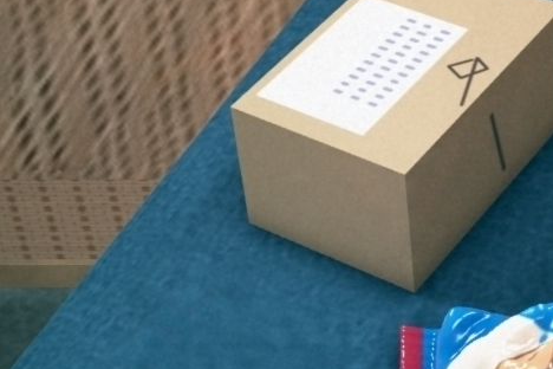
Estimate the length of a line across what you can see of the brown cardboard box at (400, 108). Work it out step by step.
Actual size ≈ 10.2 cm
Opposite edges: (313, 32), (499, 195)
Size in pixels = √((499 − 313)² + (195 − 32)²) = 247 px
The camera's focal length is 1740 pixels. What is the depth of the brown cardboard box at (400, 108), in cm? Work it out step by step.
Depth = focal length × actual size ÷ size in pixels = 1740 × 10.2 ÷ 247 = 71.9 cm
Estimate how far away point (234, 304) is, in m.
0.686
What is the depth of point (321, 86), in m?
0.688
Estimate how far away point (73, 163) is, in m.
1.575
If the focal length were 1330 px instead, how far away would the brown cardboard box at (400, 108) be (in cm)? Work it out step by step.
Depth = focal length × actual size ÷ size in pixels = 1330 × 10.2 ÷ 247 = 54.9 cm
